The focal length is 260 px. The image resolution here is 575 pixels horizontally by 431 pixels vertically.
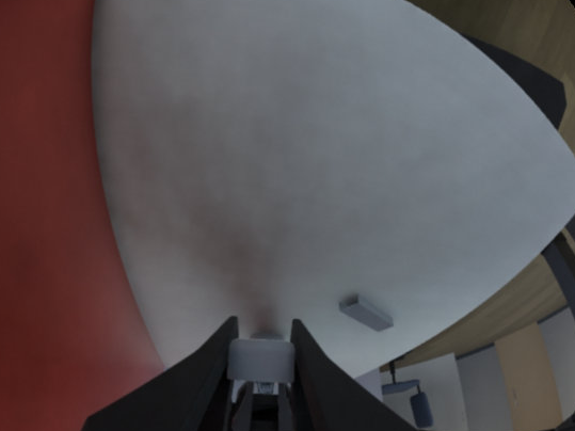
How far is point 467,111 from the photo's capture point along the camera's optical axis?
0.217ft

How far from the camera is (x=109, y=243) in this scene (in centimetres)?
10.0

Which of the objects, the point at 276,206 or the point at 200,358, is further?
the point at 276,206

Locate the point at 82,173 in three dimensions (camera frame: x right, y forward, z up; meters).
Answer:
(-0.069, 0.068, 0.016)

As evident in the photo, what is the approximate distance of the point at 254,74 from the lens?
6.3 centimetres

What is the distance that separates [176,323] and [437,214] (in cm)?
18.6

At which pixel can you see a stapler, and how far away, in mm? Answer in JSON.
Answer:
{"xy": [274, 352], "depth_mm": 75}

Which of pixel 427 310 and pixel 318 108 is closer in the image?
pixel 318 108

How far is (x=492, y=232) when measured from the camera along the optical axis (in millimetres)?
103

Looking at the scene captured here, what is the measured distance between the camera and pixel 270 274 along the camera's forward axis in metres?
0.124

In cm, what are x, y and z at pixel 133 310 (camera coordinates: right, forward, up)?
(-10.5, 14.7, -6.5)

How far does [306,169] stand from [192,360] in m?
0.068

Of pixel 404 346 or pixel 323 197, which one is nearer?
pixel 323 197

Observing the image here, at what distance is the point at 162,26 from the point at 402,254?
0.421 feet

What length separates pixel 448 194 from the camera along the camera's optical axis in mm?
89

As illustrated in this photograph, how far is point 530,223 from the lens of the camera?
3.89 inches

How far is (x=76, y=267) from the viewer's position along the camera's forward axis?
0.072 m

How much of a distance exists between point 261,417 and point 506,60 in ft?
3.013
